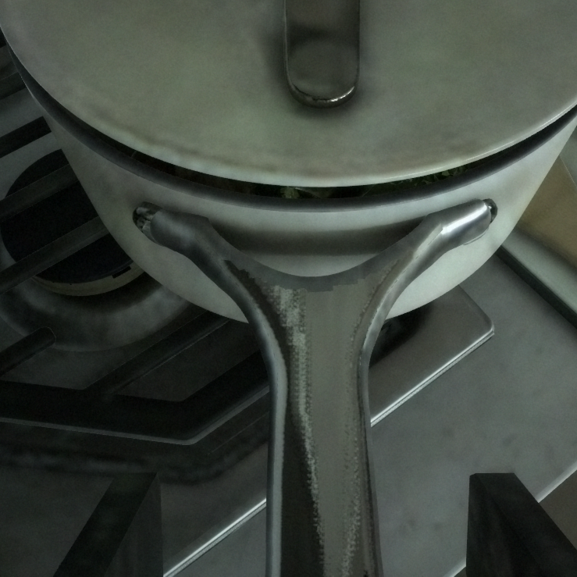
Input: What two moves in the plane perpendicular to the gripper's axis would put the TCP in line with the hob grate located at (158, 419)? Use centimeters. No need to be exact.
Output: 6 centimeters to the left; 4 centimeters down
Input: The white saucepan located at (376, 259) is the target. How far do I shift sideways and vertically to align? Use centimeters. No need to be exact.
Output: 2 centimeters to the right; 4 centimeters up
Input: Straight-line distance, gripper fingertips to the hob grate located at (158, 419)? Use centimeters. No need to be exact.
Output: 16 centimeters
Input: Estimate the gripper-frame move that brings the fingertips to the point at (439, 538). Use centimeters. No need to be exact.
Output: 6 centimeters to the right; 9 centimeters down; 16 centimeters forward
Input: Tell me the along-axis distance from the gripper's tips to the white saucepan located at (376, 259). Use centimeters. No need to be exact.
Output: 6 centimeters
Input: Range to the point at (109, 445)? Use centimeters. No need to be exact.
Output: 30 centimeters
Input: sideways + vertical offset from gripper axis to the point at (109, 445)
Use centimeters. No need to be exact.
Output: 9 centimeters to the left; 6 centimeters down
